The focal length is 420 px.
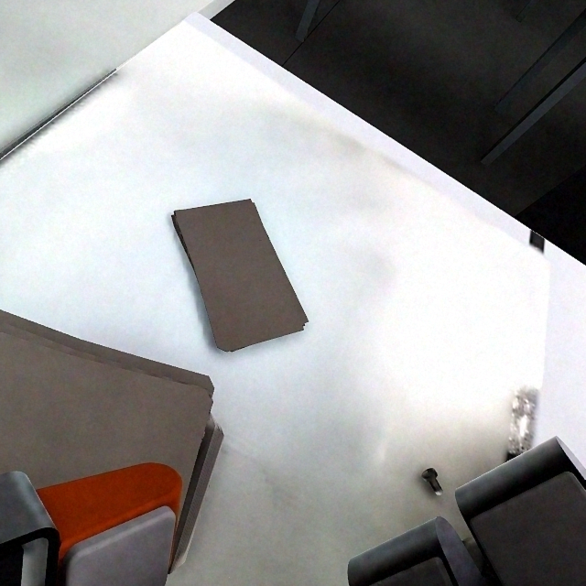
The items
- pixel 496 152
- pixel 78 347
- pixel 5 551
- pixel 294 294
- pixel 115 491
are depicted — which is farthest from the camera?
pixel 496 152

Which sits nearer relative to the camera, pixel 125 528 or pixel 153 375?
pixel 125 528

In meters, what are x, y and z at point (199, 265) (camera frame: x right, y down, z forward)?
(-0.064, -0.019, 0.286)

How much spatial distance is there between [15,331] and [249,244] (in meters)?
0.162

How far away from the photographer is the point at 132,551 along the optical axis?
0.297 ft

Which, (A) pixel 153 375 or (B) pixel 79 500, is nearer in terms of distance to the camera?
(B) pixel 79 500

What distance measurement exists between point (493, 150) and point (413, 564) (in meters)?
1.954

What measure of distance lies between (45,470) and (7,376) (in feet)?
0.134

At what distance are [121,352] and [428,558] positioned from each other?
0.152 metres

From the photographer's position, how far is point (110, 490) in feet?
0.320

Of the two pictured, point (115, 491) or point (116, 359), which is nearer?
point (115, 491)

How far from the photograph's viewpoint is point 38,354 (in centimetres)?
17.8

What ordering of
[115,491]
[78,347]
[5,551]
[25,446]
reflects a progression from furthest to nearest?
[78,347] > [25,446] > [115,491] > [5,551]

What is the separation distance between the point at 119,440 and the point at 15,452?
37 millimetres

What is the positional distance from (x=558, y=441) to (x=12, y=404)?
0.187 metres

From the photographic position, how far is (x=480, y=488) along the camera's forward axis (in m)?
0.104

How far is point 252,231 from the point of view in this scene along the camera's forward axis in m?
0.314

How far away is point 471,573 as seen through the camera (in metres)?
0.105

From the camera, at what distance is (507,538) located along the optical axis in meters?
0.094

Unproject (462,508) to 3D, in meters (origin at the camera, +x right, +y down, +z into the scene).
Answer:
(0.042, 0.054, 0.104)

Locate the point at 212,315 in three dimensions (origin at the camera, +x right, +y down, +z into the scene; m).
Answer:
(-0.052, 0.015, 0.274)

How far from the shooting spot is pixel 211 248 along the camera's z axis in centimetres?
29.5

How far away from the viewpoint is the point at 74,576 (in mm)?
82
